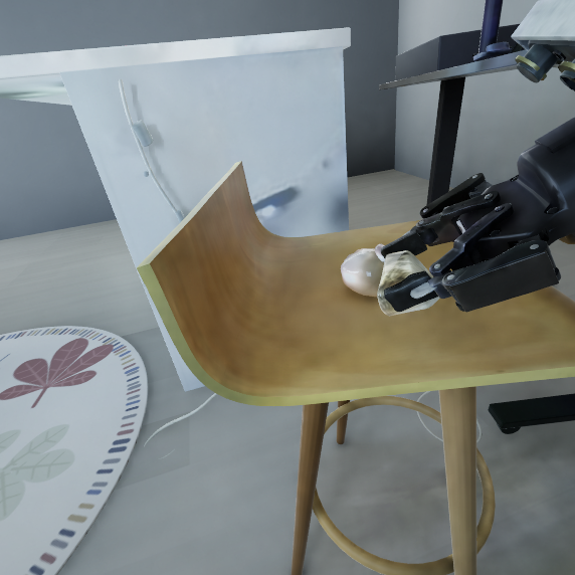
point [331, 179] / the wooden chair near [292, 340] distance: 68.6 centimetres
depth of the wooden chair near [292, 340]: 31.6 centimetres
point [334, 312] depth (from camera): 35.5 centimetres
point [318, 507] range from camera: 53.3 centimetres
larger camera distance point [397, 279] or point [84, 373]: point [84, 373]
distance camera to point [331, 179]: 89.6 centimetres
